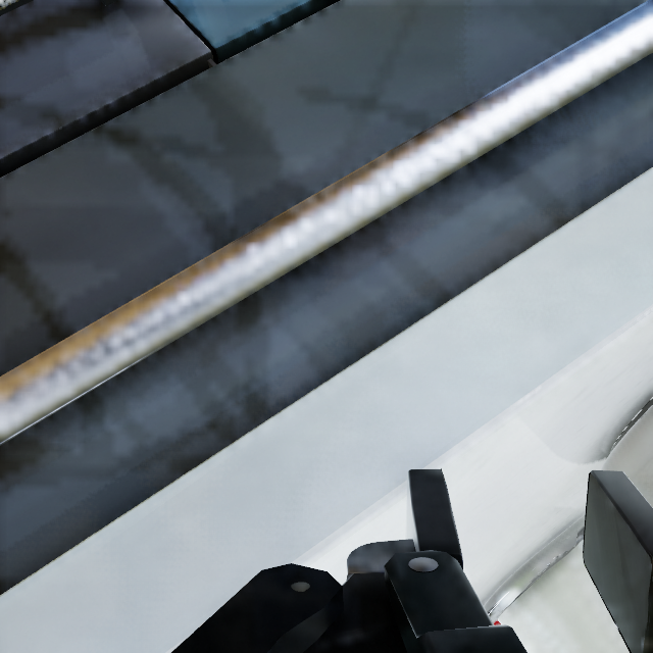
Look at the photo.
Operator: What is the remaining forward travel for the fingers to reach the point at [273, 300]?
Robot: It's 0.091 m.
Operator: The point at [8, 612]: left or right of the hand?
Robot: Pretty sure it's left.
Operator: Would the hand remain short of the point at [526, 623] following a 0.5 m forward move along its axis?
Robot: No.
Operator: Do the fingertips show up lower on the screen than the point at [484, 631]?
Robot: No.
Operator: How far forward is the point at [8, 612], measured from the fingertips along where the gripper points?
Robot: It's 0.009 m.
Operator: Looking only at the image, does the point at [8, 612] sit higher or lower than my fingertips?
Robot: In the image, the point at [8, 612] appears lower than the fingertips.
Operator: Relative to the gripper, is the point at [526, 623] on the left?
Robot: No.
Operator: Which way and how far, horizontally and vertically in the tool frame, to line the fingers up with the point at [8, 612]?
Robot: Shift 0.113 m left and 0.032 m down.
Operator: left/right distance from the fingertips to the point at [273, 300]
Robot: It's 0.058 m left.
